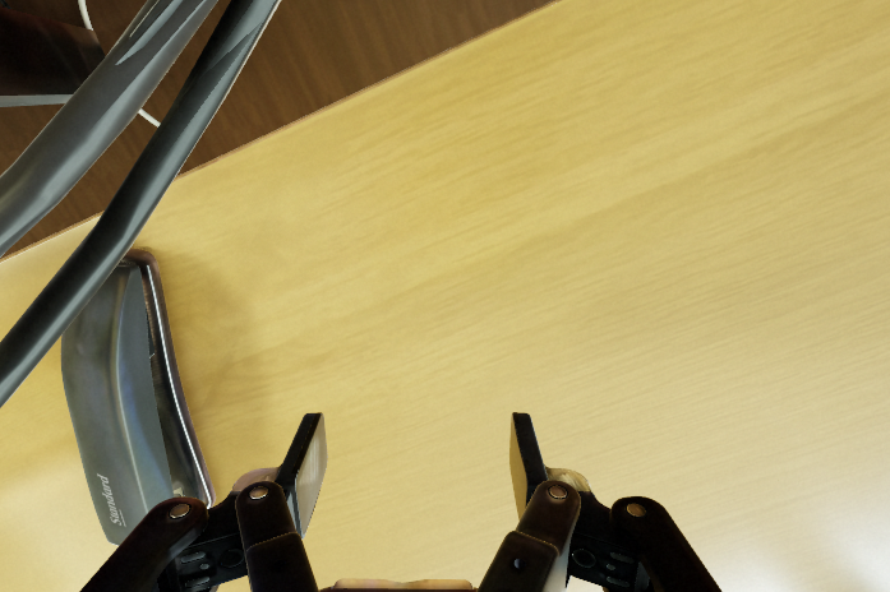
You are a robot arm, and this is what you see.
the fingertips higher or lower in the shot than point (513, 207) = lower
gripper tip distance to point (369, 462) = 16 cm
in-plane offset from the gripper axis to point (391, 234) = 2 cm left and 4 cm up
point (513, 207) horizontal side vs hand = right
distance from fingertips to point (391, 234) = 12 cm
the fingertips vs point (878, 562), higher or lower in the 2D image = higher
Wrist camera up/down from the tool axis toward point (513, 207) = up
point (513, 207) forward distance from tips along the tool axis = 11 cm
